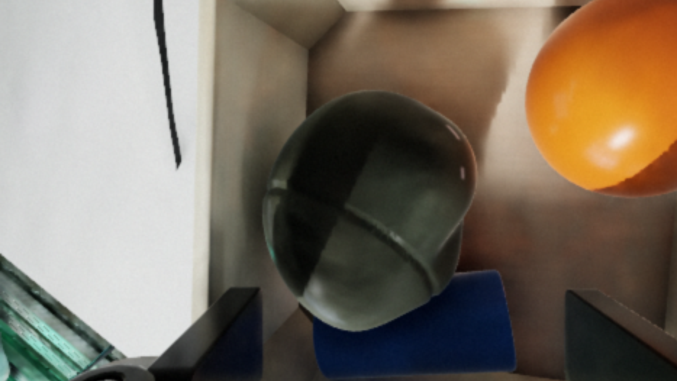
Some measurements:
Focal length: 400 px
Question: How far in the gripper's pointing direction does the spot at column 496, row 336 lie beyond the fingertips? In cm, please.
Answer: about 0.9 centimeters

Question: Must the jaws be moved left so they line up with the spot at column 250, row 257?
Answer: yes

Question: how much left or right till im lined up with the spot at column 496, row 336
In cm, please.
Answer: right by 2.5 centimeters

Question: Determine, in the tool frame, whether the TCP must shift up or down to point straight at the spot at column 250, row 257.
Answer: up

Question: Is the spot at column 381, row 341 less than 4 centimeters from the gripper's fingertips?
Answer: yes

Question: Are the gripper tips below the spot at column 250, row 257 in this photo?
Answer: yes

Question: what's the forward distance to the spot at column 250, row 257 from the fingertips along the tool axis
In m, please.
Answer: about 0.012 meters

